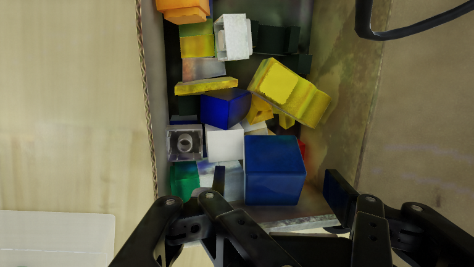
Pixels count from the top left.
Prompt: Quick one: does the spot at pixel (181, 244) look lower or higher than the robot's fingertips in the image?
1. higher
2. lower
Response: 2

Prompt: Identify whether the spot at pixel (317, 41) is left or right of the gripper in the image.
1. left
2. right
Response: 2

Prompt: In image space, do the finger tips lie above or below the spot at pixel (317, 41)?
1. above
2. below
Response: 2

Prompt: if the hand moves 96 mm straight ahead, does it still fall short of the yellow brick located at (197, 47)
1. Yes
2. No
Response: 2

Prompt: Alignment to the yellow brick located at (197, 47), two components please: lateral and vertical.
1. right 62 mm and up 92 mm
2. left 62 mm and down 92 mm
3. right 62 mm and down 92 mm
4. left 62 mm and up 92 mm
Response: 4

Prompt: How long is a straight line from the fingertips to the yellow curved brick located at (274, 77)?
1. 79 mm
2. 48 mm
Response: 1

